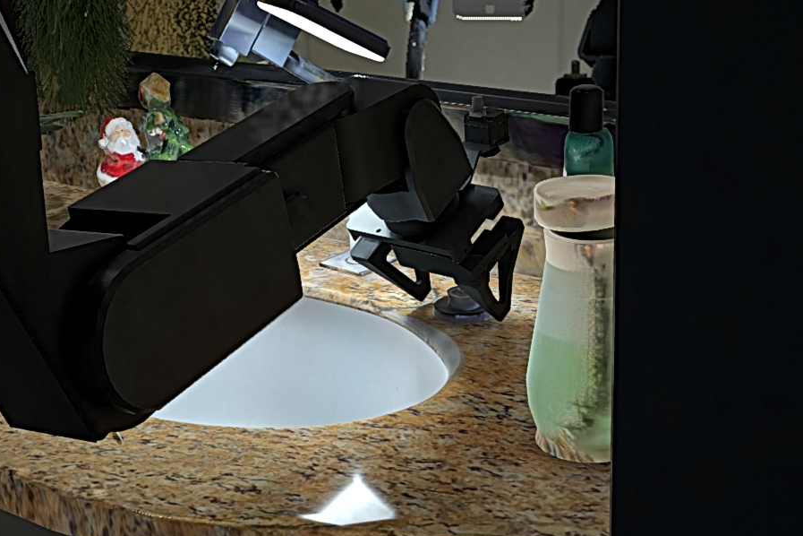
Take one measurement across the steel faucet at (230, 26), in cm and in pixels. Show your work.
True size ≈ 3.5 cm
Edge pixels: (215, 19), (254, 39)
Size in pixels = √((254 − 215)² + (39 − 19)²) = 44 px
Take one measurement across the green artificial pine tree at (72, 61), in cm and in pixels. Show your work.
True size ≈ 9.0 cm
Edge pixels: (27, 61), (127, 61)
Size in pixels = 127 − 27 = 100 px
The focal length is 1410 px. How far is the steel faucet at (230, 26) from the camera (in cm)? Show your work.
Depth = focal length × true size ÷ size in pixels = 1410 × 3.5 ÷ 44 = 112.2 cm
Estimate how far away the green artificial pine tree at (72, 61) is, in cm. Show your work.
Depth = focal length × true size ÷ size in pixels = 1410 × 9.0 ÷ 100 = 126.9 cm
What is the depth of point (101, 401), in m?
0.691
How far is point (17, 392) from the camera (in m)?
0.706
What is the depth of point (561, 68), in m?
1.074
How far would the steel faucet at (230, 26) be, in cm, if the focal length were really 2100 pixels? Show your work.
Depth = focal length × true size ÷ size in pixels = 2100 × 3.5 ÷ 44 = 167.0 cm
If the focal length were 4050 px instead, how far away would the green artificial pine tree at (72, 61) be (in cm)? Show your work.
Depth = focal length × true size ÷ size in pixels = 4050 × 9.0 ÷ 100 = 364.5 cm
